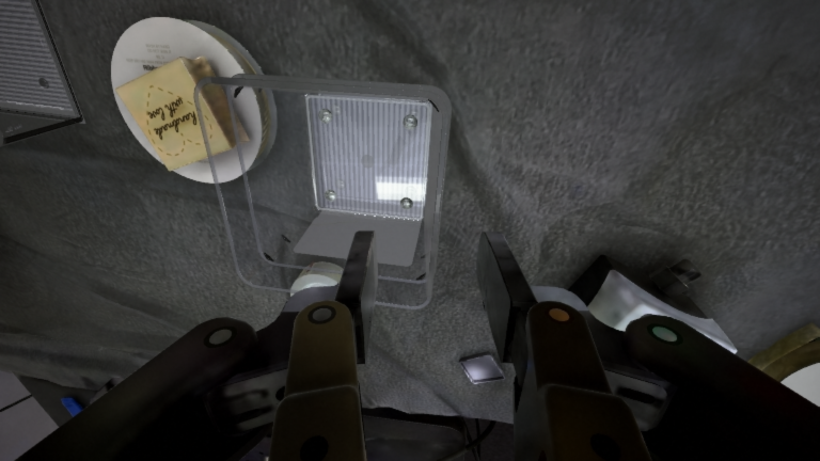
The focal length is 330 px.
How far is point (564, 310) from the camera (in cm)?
7.2
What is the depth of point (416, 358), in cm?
32.2
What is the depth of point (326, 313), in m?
0.070
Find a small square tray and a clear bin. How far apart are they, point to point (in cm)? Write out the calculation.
Small square tray: pixel (475, 366), depth ≈ 31.2 cm
Clear bin: pixel (357, 165), depth ≈ 21.1 cm
Offset across the image ≈ 19.3 cm
Depth offset = 31.2 − 21.1 = 10.1 cm
Distance = √(offset across the image² + depth offset²) = √(19.3² + 10.1²) = 21.8 cm
